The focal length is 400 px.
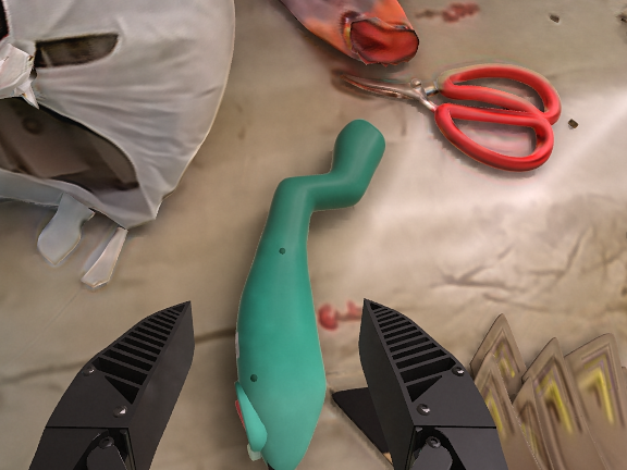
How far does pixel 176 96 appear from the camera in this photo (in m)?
0.240

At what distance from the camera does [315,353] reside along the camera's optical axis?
0.230 m

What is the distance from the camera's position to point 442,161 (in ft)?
1.089

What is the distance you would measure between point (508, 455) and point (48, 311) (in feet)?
0.993

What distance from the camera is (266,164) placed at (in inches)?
12.67

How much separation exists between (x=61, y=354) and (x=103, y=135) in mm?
144

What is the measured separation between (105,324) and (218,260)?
8.6 centimetres

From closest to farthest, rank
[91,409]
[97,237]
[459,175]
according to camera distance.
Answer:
1. [91,409]
2. [97,237]
3. [459,175]

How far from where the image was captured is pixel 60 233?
279 mm

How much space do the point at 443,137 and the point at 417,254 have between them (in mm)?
110

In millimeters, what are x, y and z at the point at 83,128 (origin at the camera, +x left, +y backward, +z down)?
(142, -239, -65)

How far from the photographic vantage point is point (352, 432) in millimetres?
245

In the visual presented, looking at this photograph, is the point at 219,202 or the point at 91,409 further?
the point at 219,202

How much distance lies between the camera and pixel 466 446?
0.103 meters

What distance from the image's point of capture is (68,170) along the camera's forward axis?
25.4cm

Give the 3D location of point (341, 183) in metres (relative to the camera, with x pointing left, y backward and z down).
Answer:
(-0.019, -0.280, -0.036)

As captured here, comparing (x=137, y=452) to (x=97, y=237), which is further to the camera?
(x=97, y=237)
